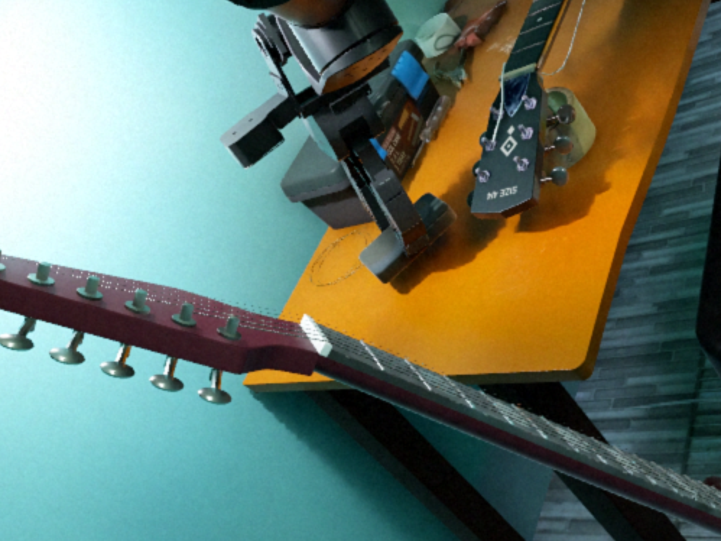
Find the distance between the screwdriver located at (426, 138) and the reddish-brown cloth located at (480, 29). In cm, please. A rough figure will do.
23
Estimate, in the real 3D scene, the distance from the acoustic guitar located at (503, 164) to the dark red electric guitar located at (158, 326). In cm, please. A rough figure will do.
51
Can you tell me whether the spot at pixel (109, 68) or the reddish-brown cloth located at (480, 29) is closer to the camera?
spot at pixel (109, 68)
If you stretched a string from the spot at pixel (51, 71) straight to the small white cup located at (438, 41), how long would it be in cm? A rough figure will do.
59
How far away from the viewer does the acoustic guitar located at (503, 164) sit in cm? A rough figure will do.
86
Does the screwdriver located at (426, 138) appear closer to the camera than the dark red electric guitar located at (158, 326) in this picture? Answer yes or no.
no
